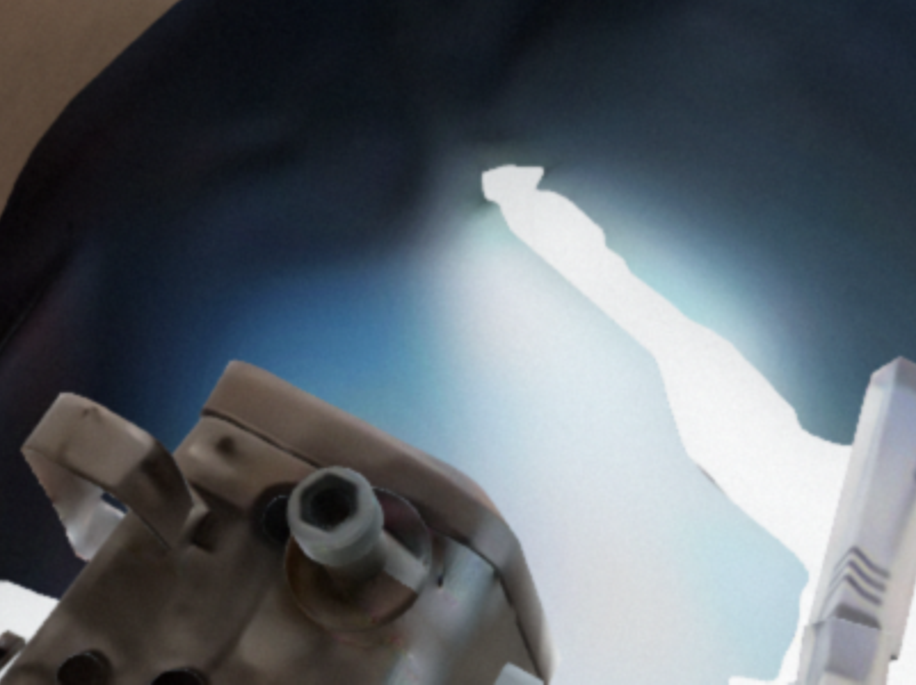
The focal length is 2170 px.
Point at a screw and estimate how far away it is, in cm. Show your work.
Pixel: (330, 514)
Opposite edges: (302, 550), (379, 504)
Size in pixels = √((379 − 302)² + (550 − 504)²) = 90 px
Physical size ≈ 1.5 cm
Distance from the camera = focal length × physical size ÷ size in pixels = 2170 × 1.5 ÷ 90 = 36.2 cm
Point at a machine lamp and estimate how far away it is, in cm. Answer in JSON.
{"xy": [850, 638], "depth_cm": 45.4}
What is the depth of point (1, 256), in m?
0.701
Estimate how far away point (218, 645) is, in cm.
39.0
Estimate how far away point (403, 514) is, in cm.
39.4
